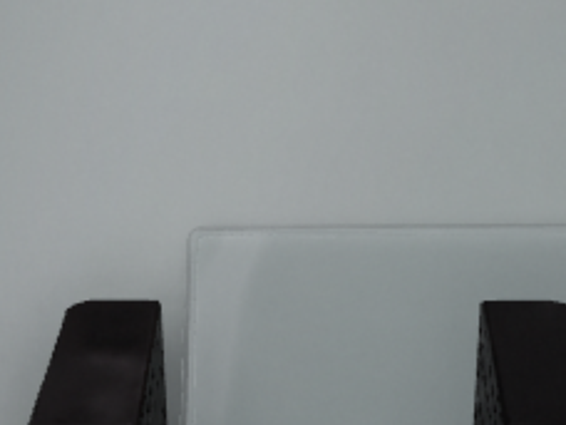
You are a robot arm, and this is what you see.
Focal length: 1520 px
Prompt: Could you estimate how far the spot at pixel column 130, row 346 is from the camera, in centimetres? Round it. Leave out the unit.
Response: 11

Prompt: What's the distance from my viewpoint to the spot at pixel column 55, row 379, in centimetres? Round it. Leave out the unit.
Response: 11

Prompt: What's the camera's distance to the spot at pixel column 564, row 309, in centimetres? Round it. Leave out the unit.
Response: 12

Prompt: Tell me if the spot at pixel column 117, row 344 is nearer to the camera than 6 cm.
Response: Nope.

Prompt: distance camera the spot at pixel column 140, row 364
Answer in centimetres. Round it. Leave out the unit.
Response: 11

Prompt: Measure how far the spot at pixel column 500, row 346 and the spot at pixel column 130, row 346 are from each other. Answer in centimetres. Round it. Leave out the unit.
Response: 3

